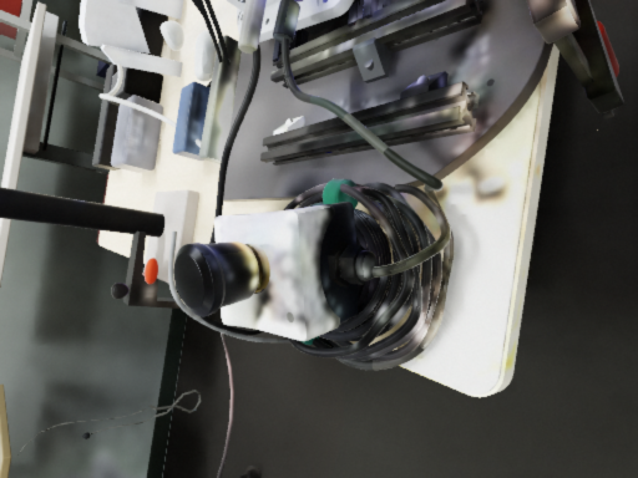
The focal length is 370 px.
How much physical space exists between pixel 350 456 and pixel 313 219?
1.230 meters

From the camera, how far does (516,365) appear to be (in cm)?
88.3

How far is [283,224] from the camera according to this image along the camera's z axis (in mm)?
210

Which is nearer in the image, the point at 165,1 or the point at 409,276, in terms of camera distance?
the point at 409,276

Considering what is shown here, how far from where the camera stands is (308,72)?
33.6 centimetres

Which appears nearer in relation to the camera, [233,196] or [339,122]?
[339,122]

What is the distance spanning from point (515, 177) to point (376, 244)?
90 mm

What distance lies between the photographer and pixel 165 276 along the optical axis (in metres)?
0.511

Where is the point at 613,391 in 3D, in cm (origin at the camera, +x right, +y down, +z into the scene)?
(59.1, 30.6, 74.7)

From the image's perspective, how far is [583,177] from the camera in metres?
0.829

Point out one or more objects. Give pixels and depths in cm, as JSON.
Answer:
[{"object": "emergency stop button box", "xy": [297, 300], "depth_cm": 20.8}]

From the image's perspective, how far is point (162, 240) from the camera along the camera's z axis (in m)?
0.534

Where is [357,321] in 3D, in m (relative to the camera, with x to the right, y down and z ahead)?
(0.025, 0.054, 0.242)

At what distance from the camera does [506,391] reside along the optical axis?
2.925 feet

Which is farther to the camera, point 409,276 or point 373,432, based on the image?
point 373,432

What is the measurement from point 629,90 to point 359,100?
2.700ft

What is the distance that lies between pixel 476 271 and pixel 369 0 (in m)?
0.202

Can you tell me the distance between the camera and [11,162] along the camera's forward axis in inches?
42.29
